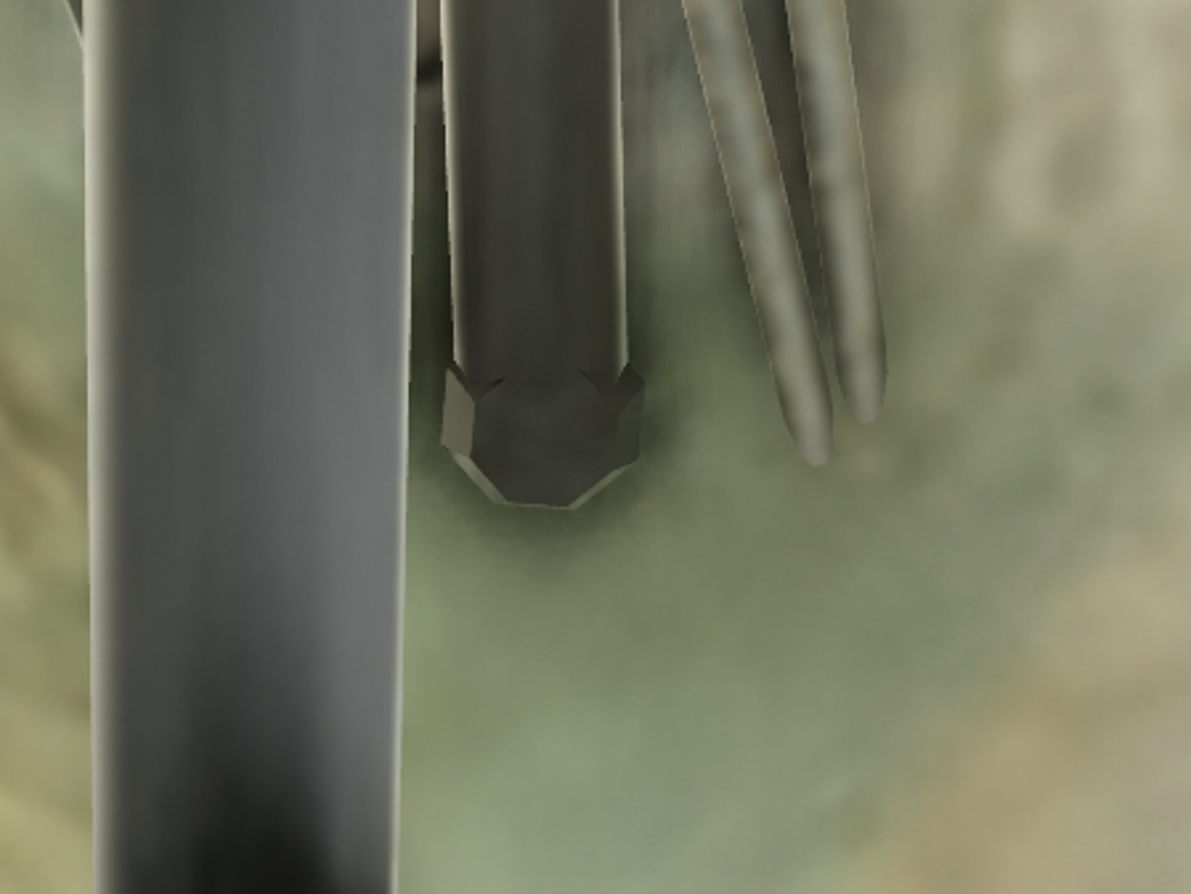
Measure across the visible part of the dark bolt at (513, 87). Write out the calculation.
Real size ≈ 1.6 cm
Edge pixels: (443, 89), (620, 86)
Apparent size = √((620 − 443)² + (89 − 86)²) = 177 px
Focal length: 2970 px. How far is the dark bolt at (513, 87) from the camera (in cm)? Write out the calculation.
Depth = focal length × real size / apparent size = 2970 × 1.6 / 177 = 26.8 cm
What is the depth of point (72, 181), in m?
0.28
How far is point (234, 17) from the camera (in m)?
0.09
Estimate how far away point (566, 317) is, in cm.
26.6
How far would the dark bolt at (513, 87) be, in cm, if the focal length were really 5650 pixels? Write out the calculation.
Depth = focal length × real size / apparent size = 5650 × 1.6 / 177 = 51.1 cm
